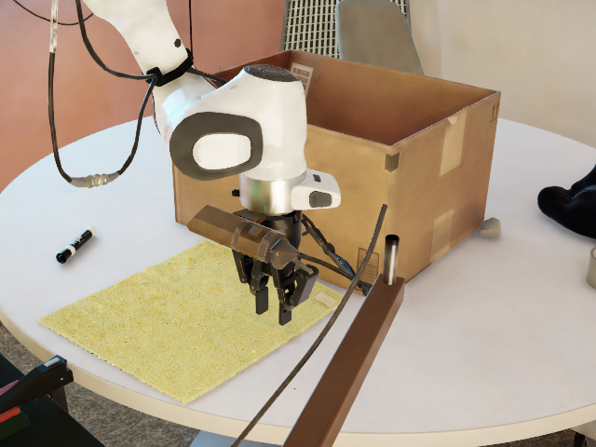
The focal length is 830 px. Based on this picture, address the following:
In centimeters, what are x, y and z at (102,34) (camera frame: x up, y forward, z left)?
(64.5, 282.7, 66.7)

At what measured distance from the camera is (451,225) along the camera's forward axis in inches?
57.11

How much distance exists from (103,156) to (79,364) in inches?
31.17

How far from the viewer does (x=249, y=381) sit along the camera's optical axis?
1127 mm

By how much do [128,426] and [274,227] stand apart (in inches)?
48.82

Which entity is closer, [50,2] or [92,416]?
[92,416]

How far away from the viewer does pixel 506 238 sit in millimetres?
1528

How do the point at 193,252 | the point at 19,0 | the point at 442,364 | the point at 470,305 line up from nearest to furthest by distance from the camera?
1. the point at 442,364
2. the point at 470,305
3. the point at 193,252
4. the point at 19,0

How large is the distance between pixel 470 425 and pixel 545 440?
1.174 m

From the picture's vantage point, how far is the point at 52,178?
1.738m

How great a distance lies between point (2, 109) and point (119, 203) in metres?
1.222

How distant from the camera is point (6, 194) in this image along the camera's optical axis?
5.450ft

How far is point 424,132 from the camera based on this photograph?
1.259 m

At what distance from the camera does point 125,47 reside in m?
2.909

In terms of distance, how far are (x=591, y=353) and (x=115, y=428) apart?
131.9 cm

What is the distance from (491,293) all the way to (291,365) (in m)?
0.383

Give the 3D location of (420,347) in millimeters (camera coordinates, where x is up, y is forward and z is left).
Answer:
(-180, 1208, -178)

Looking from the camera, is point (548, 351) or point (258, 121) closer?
point (258, 121)

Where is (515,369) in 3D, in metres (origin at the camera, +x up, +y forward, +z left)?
(-0.204, 1.166, -0.304)

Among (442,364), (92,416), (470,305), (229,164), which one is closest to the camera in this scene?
(229,164)

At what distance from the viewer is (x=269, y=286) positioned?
1347 millimetres

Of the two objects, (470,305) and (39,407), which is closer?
(39,407)

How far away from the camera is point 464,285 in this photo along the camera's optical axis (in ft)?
4.502
